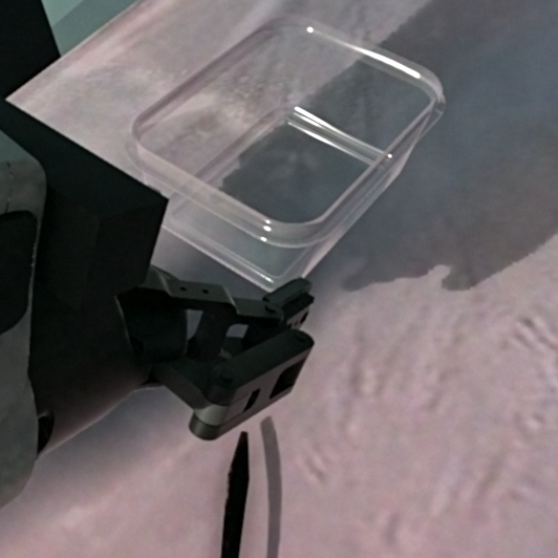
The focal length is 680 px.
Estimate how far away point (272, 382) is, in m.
0.248
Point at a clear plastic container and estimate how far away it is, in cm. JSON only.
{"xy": [307, 132], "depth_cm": 38.1}
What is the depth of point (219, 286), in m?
0.264
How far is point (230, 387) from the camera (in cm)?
22.3
